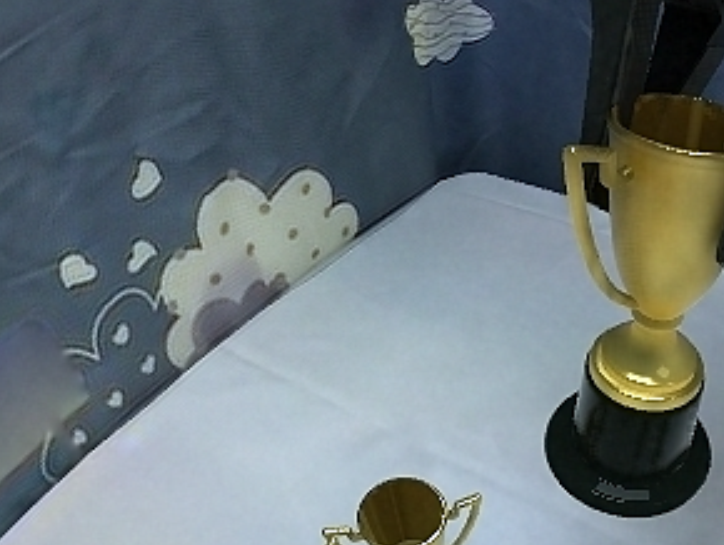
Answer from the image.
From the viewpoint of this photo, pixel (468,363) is 15 in away.
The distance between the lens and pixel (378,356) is 16 in.
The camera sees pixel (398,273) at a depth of 19 in.
